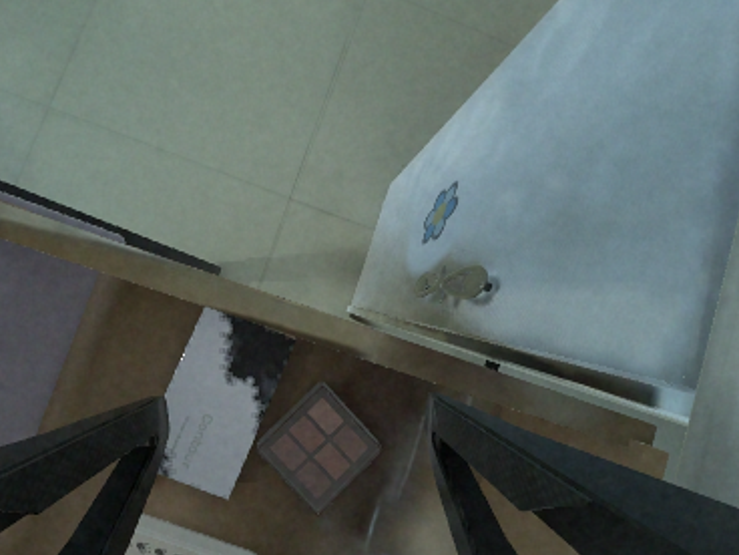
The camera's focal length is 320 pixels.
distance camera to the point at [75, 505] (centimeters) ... 17.0
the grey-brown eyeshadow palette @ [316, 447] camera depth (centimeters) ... 19.6
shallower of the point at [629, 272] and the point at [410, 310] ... point at [629, 272]
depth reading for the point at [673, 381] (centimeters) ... 12.4
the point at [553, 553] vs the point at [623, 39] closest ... point at [553, 553]
